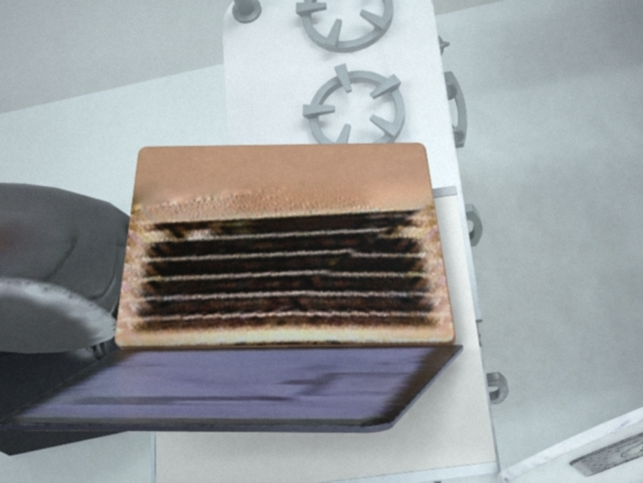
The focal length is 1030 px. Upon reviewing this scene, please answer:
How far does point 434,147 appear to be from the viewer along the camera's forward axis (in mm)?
1351

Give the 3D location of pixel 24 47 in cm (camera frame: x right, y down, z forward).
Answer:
(-60.4, -39.5, 212.1)

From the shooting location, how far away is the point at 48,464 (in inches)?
69.21

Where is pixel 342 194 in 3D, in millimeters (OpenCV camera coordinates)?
(19, -41, 908)

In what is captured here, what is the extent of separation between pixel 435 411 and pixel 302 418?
0.639 feet

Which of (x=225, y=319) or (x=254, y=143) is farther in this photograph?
(x=254, y=143)

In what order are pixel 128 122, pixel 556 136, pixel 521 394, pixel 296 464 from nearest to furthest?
pixel 296 464 → pixel 521 394 → pixel 556 136 → pixel 128 122

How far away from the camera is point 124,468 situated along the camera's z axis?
1.734m

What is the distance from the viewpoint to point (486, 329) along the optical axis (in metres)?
1.728

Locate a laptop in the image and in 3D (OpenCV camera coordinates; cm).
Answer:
[239,300], at (-7.1, 5.1, 88.6)

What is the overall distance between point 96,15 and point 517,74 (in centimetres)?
86.6

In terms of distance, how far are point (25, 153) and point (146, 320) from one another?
1.223 m

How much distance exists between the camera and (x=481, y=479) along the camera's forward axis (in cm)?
82.1

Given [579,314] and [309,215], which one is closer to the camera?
[309,215]

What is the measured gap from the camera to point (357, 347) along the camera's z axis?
844 mm

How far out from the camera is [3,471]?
1.766 metres

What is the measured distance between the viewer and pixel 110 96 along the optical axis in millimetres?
2039

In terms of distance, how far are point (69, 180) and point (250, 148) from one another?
1.113m
